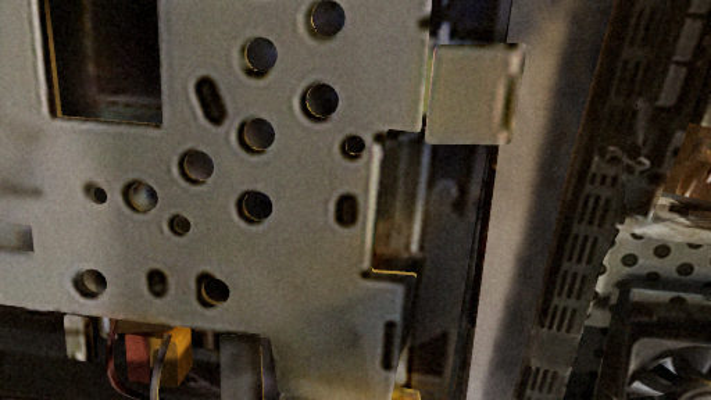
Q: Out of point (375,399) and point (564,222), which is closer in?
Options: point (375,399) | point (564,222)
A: point (375,399)
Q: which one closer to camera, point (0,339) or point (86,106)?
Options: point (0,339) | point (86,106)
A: point (86,106)
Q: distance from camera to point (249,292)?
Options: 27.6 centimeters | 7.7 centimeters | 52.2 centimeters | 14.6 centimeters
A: 7.7 centimeters
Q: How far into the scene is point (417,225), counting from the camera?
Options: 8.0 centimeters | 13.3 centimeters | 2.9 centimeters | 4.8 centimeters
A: 8.0 centimeters
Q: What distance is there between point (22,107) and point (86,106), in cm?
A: 1.0 centimeters
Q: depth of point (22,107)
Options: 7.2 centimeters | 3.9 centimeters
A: 7.2 centimeters
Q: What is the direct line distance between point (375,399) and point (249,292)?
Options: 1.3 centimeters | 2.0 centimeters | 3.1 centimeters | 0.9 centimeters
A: 3.1 centimeters
